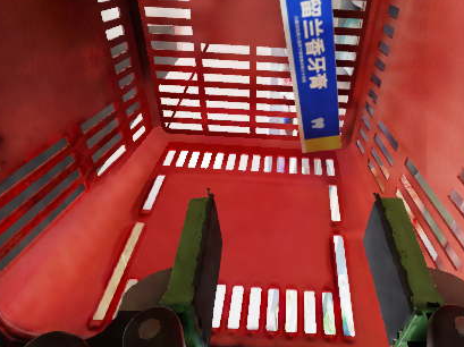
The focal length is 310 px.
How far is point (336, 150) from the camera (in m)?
0.377
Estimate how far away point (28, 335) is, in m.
0.215
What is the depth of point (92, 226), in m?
0.273
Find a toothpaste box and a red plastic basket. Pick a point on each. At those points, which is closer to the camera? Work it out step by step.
Toothpaste box: pixel (312, 70), depth ≈ 27.7 cm
Red plastic basket: pixel (23, 73), depth ≈ 19.5 cm
Compare the depths: 19.5 < 27.7
Answer: red plastic basket
